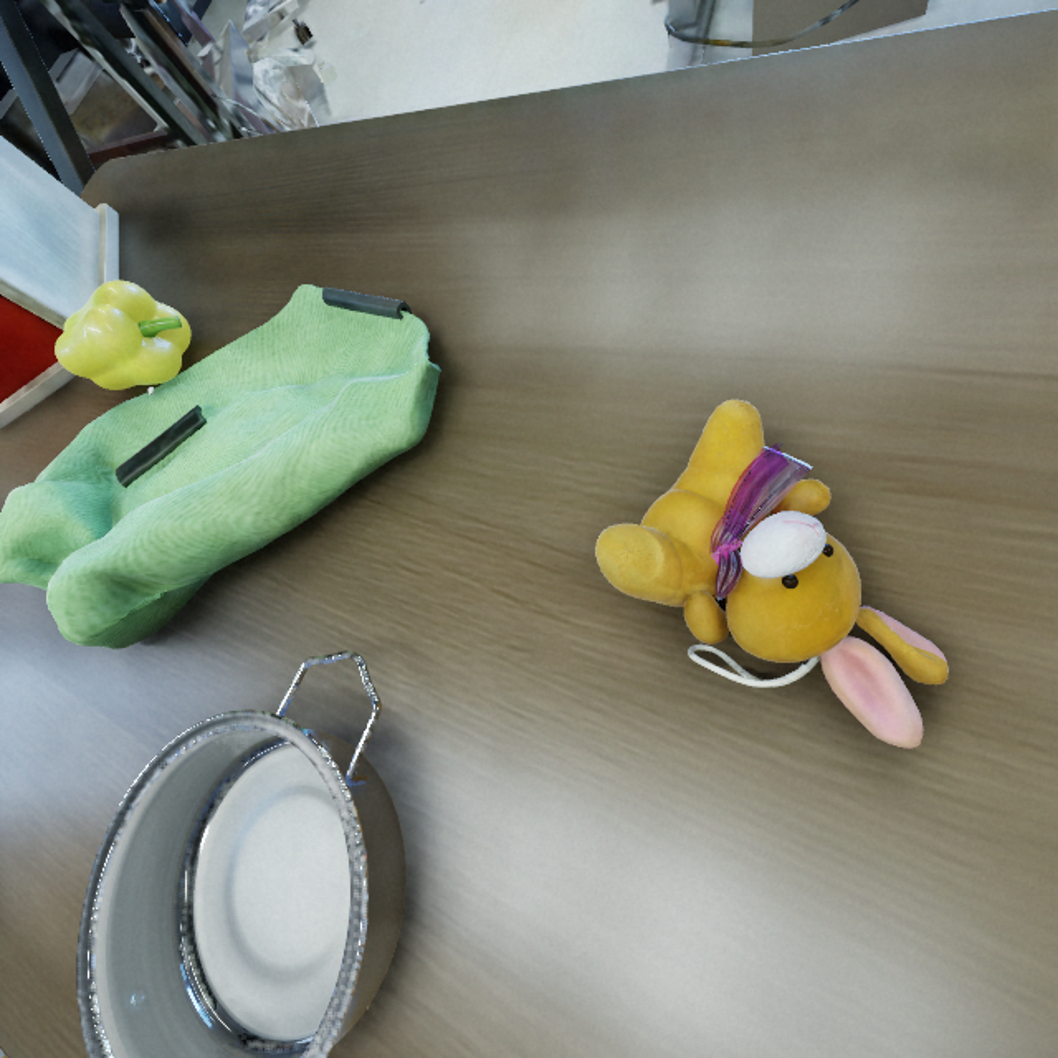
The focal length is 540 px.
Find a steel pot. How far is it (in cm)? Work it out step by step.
Location: (275, 919)
Edge pixels: (97, 853), (405, 853)
Apparent size = 405 - 97 = 308 px
Real size ≈ 9.6 cm
Depth = focal length · real size / apparent size = 540 · 9.6 / 308 = 16.8 cm
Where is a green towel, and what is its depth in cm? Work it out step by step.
Location: (300, 420)
Edge pixels: (39, 588), (414, 317)
Apparent size = √((414 - 39)² + (588 - 317)²) = 463 px
Real size ≈ 20.0 cm
Depth = focal length · real size / apparent size = 540 · 20.0 / 463 = 23.3 cm
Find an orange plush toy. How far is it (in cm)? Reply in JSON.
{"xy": [706, 518], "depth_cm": 13.5}
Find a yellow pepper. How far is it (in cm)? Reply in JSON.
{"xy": [151, 334], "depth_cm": 27.3}
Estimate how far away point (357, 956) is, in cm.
12.7
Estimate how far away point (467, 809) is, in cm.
16.1
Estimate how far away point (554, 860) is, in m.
0.15
